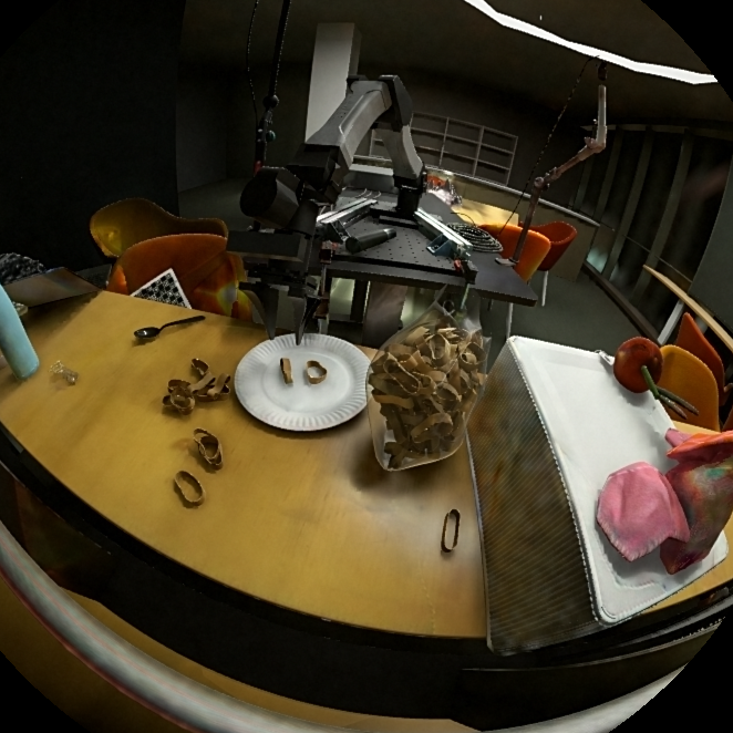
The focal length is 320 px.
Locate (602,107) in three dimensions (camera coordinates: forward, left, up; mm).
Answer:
(330, -459, 476)

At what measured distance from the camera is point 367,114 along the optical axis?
0.39m

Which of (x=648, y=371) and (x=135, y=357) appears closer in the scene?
(x=648, y=371)

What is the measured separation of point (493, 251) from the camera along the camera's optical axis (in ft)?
2.48

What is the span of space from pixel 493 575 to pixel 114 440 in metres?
0.52

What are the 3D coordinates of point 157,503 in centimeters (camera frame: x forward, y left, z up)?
(30.1, 25.1, -17.0)

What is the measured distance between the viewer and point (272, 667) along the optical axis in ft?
1.60

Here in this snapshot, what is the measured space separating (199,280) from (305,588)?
0.94 meters

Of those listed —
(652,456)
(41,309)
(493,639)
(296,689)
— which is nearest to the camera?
(493,639)

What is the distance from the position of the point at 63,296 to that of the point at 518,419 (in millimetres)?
1050

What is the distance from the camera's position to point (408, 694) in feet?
1.53

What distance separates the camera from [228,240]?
0.32 m

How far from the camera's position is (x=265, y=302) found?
1.380ft

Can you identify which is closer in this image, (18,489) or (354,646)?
(18,489)

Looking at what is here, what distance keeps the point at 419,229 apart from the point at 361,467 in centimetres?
61.6

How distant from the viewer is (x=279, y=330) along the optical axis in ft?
1.97

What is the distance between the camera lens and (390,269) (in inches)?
22.20
